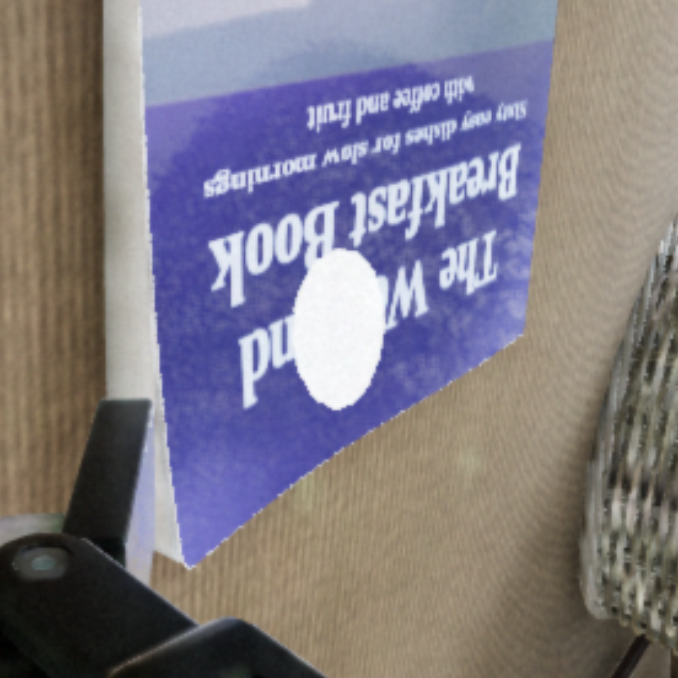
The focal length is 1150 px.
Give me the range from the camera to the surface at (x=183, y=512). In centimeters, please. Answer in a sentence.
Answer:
The z-distance from the camera to the surface at (x=183, y=512) is 19.9 cm.
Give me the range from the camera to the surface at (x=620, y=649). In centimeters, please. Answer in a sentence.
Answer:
The z-distance from the camera to the surface at (x=620, y=649) is 56.1 cm.
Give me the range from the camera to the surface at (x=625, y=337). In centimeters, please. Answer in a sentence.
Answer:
The z-distance from the camera to the surface at (x=625, y=337) is 43.1 cm.
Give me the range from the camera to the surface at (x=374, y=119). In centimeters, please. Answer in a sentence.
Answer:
The z-distance from the camera to the surface at (x=374, y=119) is 23.2 cm.
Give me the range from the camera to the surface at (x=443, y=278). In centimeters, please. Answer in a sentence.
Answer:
The z-distance from the camera to the surface at (x=443, y=278) is 27.3 cm.
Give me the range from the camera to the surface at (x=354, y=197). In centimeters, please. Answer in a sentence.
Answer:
The z-distance from the camera to the surface at (x=354, y=197) is 23.3 cm.
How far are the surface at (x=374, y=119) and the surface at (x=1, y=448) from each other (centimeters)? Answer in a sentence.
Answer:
Measured point to point, the surface at (x=374, y=119) and the surface at (x=1, y=448) are 10.0 cm apart.
